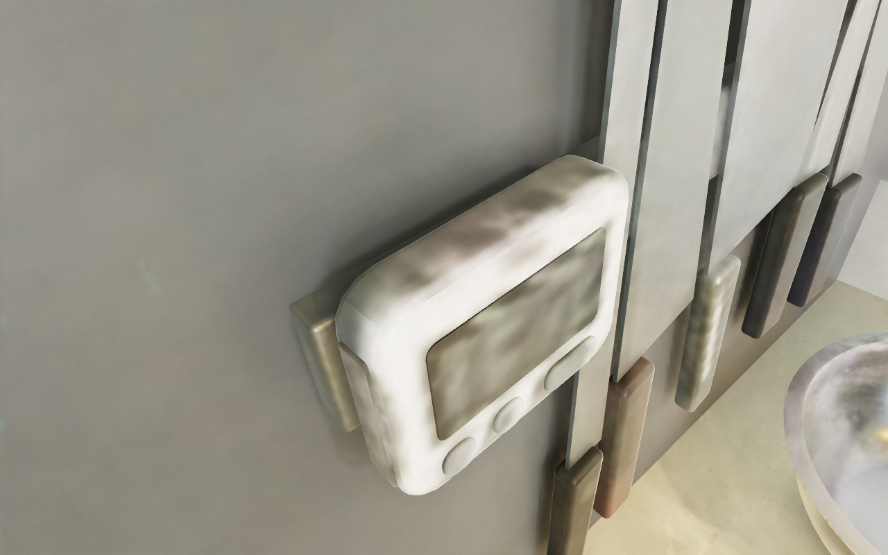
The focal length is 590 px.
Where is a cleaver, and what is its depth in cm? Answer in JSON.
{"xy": [787, 98], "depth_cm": 22.9}
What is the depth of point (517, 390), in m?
0.154
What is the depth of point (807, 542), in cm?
34.9
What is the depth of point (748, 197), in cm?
25.1
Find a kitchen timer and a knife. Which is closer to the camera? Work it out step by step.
Kitchen timer: at (464, 370), depth ≈ 13.2 cm
Knife: at (768, 285), depth ≈ 32.4 cm
Compare the depths: 13.2 < 32.4
Closer: kitchen timer
